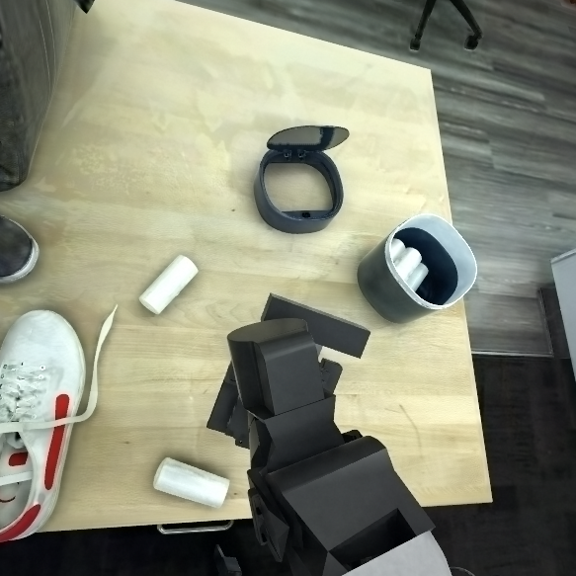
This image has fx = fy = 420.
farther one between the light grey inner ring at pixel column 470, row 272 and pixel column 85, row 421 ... The light grey inner ring at pixel column 470, row 272
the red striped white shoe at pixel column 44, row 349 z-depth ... 48 cm
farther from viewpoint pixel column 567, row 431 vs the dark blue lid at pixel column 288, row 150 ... Pixel column 567, row 431
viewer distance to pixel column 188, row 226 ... 61 cm
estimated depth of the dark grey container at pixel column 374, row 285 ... 61 cm
